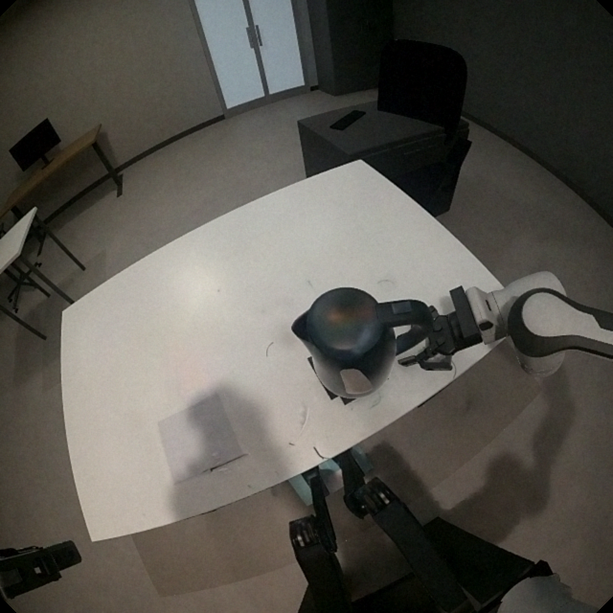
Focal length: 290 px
**Question:** how far apart the spot at [148, 346] and the kettle at pixel [364, 346]
**Answer:** It's about 56.4 centimeters.

**Question:** how far apart the spot at [318, 147] and the spot at [86, 439]
**Answer:** It's about 150.4 centimeters.

**Question:** how far apart the spot at [289, 334] and the spot at [494, 375]
**Answer:** It's about 116.5 centimeters.

**Question:** how far apart the spot at [416, 429] and the spot at [159, 565]
**Answer:** It's about 145.3 centimeters.

**Question:** 220 centimeters — is the spot at [494, 375] closer than that to the camera? Reply YES or NO.
**Answer:** YES.

**Question:** distance from camera to the spot at [86, 439]?
**Answer:** About 55.3 centimeters from the camera.

**Question:** Who is nearer to the camera, the spot at [318, 147] or the spot at [148, 346]?
**Answer:** The spot at [148, 346] is closer to the camera.

